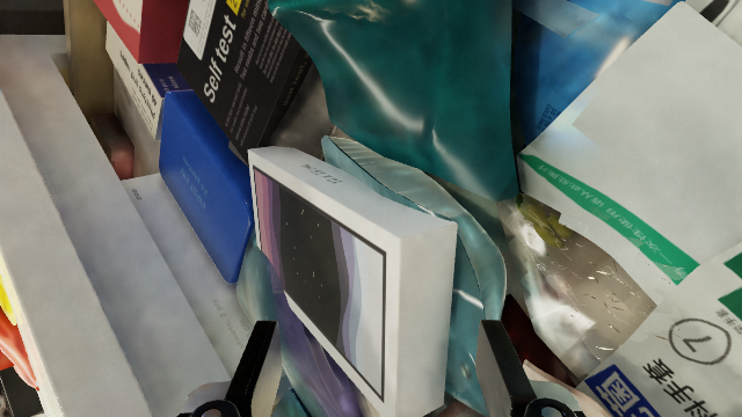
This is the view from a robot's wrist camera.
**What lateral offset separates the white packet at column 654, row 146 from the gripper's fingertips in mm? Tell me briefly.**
I'd say 91 mm right.

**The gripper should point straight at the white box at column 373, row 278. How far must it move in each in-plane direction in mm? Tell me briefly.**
Move 1 mm left and 3 mm up.

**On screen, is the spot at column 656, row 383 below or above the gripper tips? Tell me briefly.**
The spot at column 656, row 383 appears below the gripper tips in the picture.

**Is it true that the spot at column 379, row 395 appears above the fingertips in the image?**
No.

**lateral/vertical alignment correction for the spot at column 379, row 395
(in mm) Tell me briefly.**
You'd go 2 mm right and 56 mm down.

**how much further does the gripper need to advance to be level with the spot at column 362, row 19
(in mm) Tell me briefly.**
Estimated 70 mm.

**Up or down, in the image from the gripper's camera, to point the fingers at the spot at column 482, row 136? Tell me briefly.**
The gripper should go up.

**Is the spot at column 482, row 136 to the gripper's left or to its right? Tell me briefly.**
Right, as far as I can tell.

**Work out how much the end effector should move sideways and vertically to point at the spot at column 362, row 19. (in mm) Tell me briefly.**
6 mm left and 107 mm up should do it.

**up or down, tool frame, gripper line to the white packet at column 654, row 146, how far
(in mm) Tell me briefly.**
You need 65 mm up.

